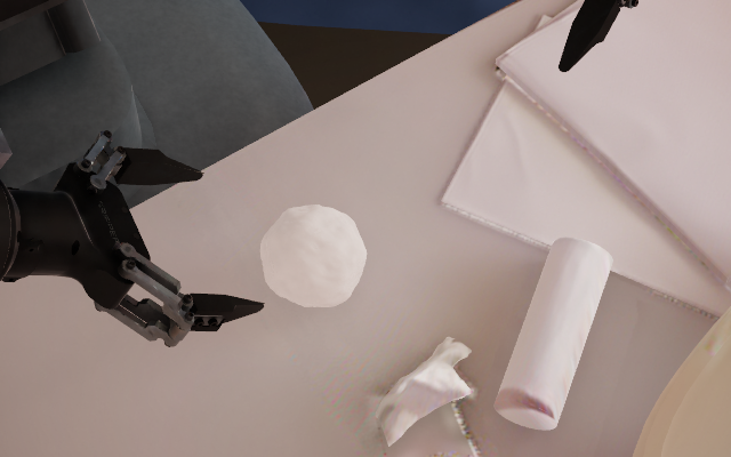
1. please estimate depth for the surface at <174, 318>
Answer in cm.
129
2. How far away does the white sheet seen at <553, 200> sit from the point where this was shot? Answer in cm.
151
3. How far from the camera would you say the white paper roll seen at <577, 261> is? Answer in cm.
145
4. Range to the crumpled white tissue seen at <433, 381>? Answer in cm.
141
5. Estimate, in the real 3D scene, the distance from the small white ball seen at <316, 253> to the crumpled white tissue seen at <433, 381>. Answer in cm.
11
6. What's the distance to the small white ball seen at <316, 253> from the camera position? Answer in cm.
141
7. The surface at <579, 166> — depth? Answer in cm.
153
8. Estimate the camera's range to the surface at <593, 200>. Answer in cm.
151
